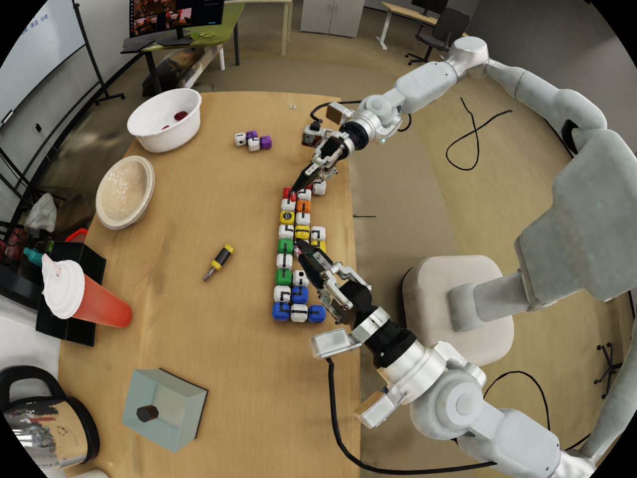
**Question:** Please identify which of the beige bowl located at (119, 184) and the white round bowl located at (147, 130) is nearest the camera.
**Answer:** the beige bowl

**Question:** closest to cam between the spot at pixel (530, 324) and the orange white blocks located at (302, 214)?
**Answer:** the orange white blocks located at (302, 214)

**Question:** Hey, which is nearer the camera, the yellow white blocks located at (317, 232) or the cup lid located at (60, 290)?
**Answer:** the cup lid

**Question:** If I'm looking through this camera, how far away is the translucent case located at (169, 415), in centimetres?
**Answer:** 24.8 centimeters

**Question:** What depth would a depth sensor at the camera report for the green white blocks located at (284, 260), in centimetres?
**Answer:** 45.7 centimeters

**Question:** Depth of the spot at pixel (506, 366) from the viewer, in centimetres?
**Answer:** 110.7 centimeters

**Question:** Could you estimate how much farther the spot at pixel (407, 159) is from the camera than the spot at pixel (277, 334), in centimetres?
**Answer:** 134.2 centimeters

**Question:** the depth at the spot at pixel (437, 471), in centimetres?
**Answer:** 18.0 centimeters

